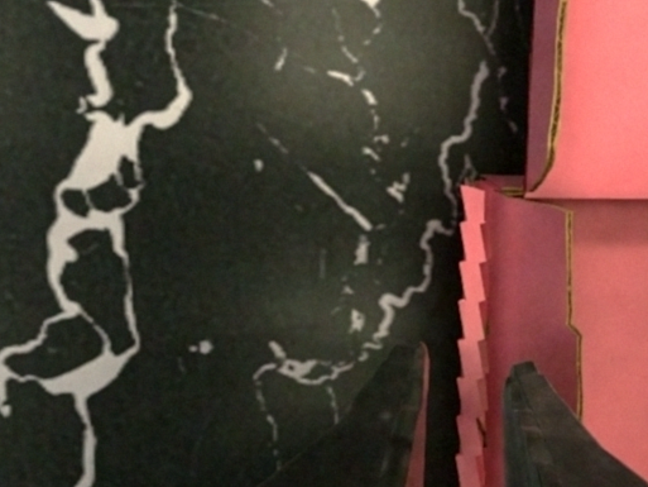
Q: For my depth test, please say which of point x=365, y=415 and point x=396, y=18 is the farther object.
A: point x=396, y=18
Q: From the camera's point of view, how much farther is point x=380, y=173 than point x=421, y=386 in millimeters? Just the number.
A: 64
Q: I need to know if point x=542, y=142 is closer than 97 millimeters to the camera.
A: no
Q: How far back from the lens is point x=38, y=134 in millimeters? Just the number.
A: 184
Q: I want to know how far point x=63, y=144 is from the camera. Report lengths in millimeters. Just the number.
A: 184
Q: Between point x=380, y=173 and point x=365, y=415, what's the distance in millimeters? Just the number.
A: 82
